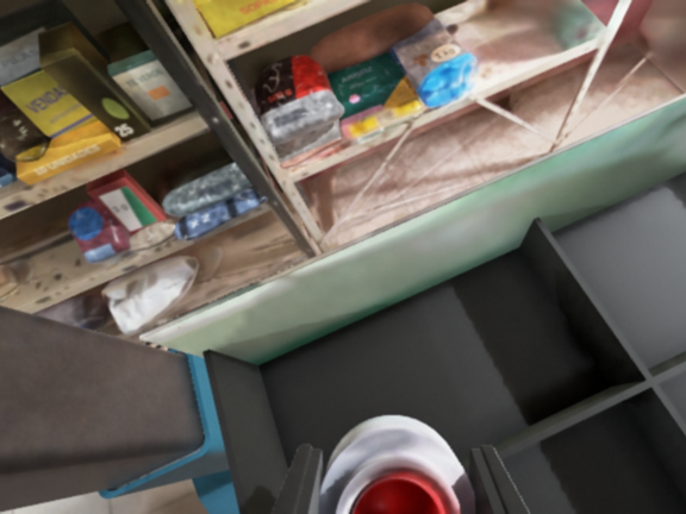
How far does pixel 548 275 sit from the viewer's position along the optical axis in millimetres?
201

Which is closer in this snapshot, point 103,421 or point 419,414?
point 419,414

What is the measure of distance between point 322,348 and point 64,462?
24.0cm

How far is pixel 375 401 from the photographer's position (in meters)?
0.207

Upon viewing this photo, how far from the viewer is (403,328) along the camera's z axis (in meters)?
0.219

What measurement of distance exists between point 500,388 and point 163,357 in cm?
41.5

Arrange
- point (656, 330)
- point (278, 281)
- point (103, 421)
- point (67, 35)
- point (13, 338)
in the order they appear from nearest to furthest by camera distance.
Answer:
point (278, 281) < point (656, 330) < point (13, 338) < point (103, 421) < point (67, 35)

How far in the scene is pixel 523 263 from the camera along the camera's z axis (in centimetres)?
21.9

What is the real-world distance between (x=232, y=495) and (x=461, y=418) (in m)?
0.978

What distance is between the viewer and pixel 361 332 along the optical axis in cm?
22.3

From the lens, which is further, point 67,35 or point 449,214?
point 67,35

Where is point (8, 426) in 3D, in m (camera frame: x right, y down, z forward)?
(-0.219, 0.113, 0.281)

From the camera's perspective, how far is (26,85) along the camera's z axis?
0.634m

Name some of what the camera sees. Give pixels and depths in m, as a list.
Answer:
- olive box (87,70): 0.601 m

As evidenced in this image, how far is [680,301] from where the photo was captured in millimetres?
193

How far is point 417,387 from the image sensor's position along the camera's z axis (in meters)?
0.205

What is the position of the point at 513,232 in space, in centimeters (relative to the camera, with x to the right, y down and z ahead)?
(9.1, -1.3, 19.8)

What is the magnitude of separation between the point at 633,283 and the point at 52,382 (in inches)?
16.30
